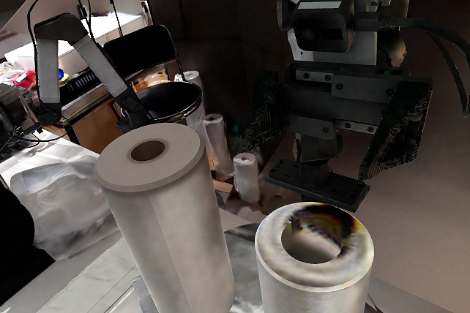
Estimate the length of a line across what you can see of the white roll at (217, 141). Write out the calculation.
Real size ≈ 36.6 cm
Edge pixels: (212, 113), (223, 170)
Size in pixels = √((223 − 212)² + (170 − 113)²) = 58 px
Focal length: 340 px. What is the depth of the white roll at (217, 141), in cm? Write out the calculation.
Distance = focal length × real size ÷ size in pixels = 340 × 36.6 ÷ 58 = 214.6 cm
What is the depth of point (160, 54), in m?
1.62
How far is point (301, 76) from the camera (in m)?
0.31
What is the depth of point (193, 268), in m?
0.36
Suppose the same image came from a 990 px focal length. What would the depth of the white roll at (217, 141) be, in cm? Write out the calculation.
Distance = focal length × real size ÷ size in pixels = 990 × 36.6 ÷ 58 = 624.7 cm
